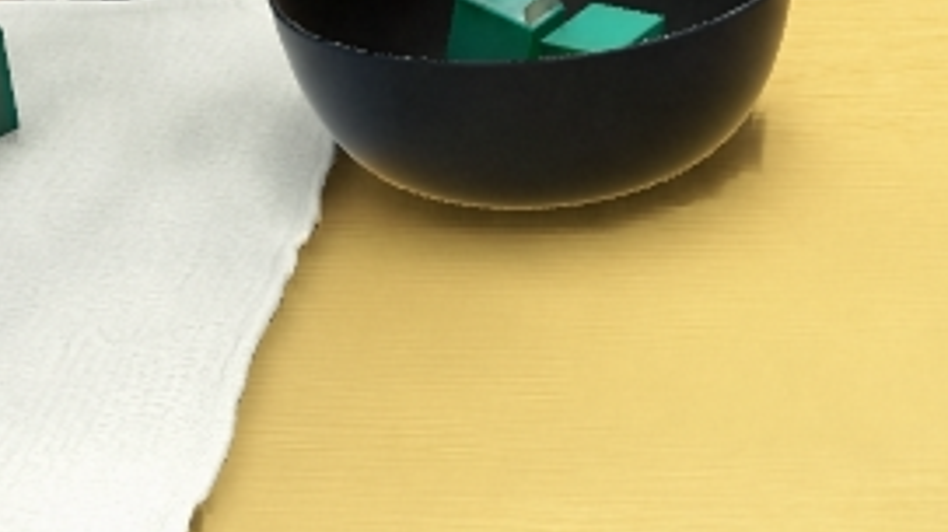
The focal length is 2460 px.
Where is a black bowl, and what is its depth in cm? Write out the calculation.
Location: (418, 117)
Edge pixels: (290, 65), (786, 23)
Size in the image = √((786 - 290)² + (65 - 23)²) = 498 px
Actual size ≈ 15.4 cm
Distance from the camera = focal length · actual size / size in the image = 2460 · 15.4 / 498 = 76.1 cm
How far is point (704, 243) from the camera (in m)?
0.755
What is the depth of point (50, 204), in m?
0.798
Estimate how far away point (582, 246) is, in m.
0.757
